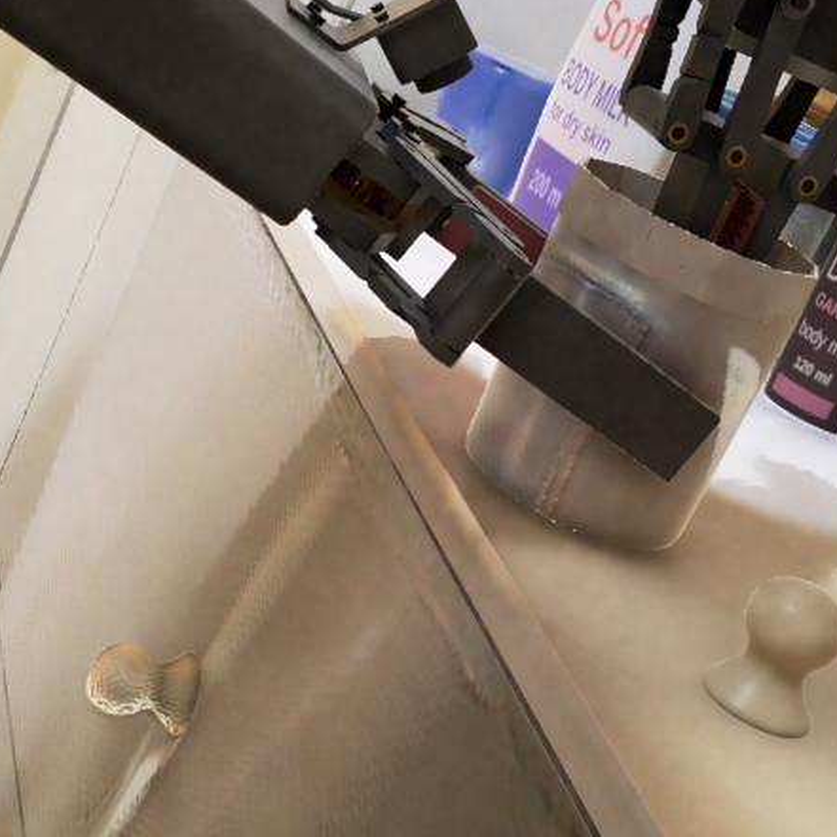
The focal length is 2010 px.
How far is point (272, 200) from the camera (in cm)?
51.0
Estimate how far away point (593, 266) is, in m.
0.554
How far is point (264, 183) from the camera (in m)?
0.508
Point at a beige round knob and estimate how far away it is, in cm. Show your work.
Location: (788, 632)
Opposite edges: (745, 722), (814, 584)
Size in the image = √((814 − 745)² + (722 − 584)²) = 154 px
True size ≈ 3.7 cm
Depth = focal length × true size / size in the image = 2010 × 3.7 / 154 = 48.3 cm
